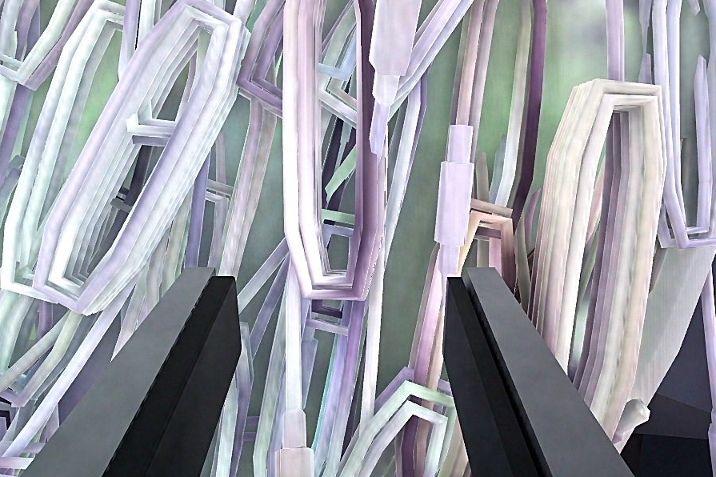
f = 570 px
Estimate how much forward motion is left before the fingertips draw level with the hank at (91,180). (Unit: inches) I'd say 1.9 inches.
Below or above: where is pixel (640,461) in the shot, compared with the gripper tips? In the shot, pixel (640,461) is below the gripper tips.
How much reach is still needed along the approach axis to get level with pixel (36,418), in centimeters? That'd be 3.9 centimeters.
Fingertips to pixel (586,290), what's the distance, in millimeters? approx 97 millimeters
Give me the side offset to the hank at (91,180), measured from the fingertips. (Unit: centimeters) Approximately 5.5 centimeters to the left.
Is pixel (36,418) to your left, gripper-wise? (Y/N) Y
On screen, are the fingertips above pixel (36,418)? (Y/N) Y.
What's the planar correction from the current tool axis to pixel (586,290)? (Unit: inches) Shift 2.5 inches to the right and 1.2 inches down.
